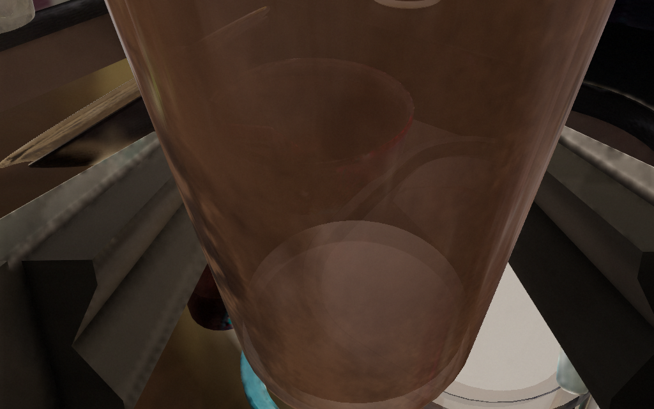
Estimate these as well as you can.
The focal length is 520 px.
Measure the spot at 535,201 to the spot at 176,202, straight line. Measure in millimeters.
About 63 millimeters.
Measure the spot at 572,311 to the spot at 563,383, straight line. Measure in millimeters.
About 163 millimeters.
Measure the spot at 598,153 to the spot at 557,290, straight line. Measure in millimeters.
About 23 millimeters.
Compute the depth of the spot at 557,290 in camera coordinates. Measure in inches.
Roughly 3.0 inches from the viewpoint.
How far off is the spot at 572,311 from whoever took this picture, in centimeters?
7.1 centimeters or so.
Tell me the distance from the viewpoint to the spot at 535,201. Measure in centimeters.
Looks like 9.3 centimeters.
